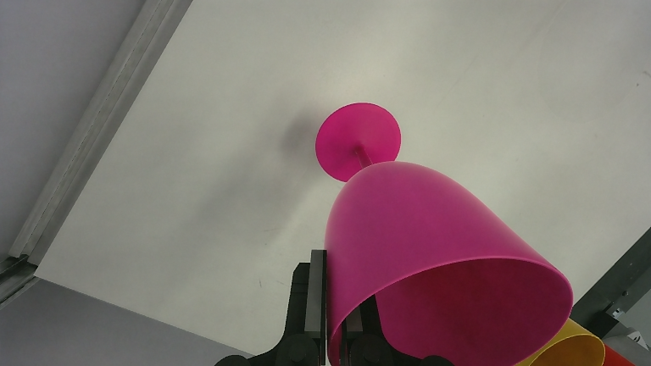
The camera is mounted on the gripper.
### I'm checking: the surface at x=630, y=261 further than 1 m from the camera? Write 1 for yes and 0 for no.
0

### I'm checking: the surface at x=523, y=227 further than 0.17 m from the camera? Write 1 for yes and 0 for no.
1

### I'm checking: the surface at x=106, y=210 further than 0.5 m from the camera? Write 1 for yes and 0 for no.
0

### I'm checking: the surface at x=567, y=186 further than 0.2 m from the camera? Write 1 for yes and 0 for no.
1

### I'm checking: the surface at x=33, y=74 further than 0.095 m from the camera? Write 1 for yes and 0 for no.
1

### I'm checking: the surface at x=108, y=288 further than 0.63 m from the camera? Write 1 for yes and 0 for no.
0

